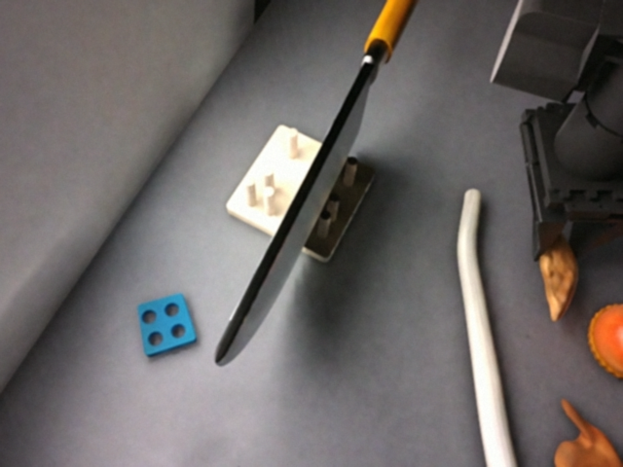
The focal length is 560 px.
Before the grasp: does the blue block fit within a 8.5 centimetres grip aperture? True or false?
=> true
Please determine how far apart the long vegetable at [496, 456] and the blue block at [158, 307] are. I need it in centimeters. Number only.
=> 29.4
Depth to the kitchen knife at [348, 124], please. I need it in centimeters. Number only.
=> 43.0
